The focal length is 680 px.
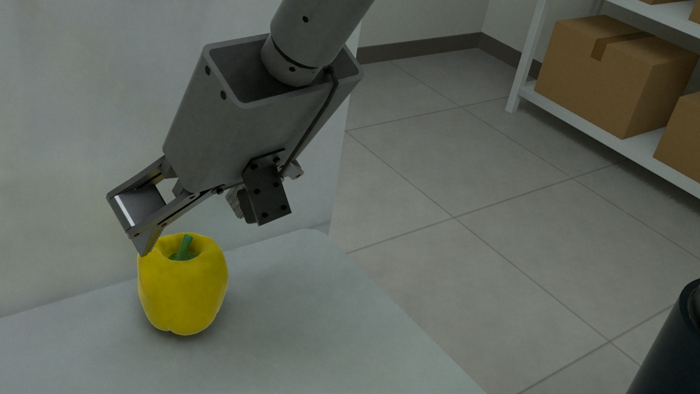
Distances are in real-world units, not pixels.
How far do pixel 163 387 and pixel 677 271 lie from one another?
75.79 inches

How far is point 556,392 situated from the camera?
158.9 cm

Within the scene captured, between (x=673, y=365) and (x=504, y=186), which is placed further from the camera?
(x=504, y=186)

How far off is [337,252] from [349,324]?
0.104 metres

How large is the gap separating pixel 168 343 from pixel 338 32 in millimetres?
337

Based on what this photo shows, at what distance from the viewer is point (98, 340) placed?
22.06 inches

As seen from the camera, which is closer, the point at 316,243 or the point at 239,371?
the point at 239,371

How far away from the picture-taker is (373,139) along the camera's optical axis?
2496mm

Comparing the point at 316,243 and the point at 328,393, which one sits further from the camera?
the point at 316,243

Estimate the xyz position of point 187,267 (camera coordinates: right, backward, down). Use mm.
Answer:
(-128, -534, 55)

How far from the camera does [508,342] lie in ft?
5.594

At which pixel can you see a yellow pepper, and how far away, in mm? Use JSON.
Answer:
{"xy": [193, 294], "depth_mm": 543}

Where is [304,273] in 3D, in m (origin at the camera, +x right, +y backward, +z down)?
(-0.045, -0.668, 0.076)

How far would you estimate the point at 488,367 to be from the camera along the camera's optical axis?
162.3 cm

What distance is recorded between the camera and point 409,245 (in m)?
1.982

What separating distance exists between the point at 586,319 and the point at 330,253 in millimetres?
1326

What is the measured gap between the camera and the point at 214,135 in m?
0.377

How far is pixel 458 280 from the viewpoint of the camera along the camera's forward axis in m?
1.880
